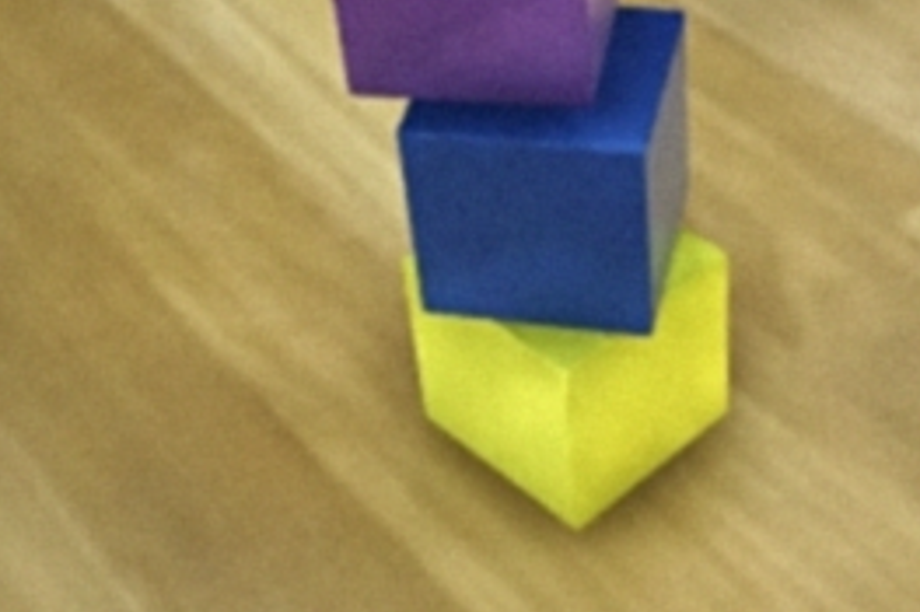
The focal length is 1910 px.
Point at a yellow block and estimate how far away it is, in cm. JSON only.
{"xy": [505, 379], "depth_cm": 20.9}
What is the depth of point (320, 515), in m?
0.220
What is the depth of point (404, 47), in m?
0.189
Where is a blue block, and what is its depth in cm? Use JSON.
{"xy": [578, 239], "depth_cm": 19.4}
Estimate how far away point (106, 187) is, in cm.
26.9
